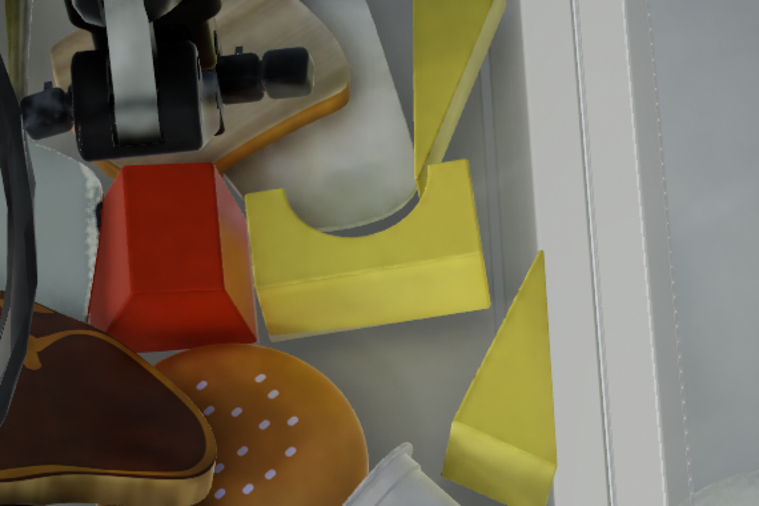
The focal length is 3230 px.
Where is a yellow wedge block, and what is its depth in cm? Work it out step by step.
Position in the image: (506, 418)
Opposite edges: (489, 497), (547, 296)
Apparent span = √((547 - 489)² + (497 - 296)²) = 209 px
Physical span ≈ 5.2 cm
Depth = focal length × physical span / apparent span = 3230 × 5.2 / 209 = 80.4 cm
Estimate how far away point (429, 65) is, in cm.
82.9
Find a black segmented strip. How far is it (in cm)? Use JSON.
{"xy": [258, 77], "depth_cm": 79.2}
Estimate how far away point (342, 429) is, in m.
0.800
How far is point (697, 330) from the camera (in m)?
0.831
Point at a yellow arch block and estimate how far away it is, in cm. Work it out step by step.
Position in the image: (400, 289)
Opposite edges: (253, 268), (479, 233)
Apparent span = √((479 - 253)² + (268 - 233)²) = 229 px
Physical span ≈ 5.7 cm
Depth = focal length × physical span / apparent span = 3230 × 5.7 / 229 = 80.4 cm
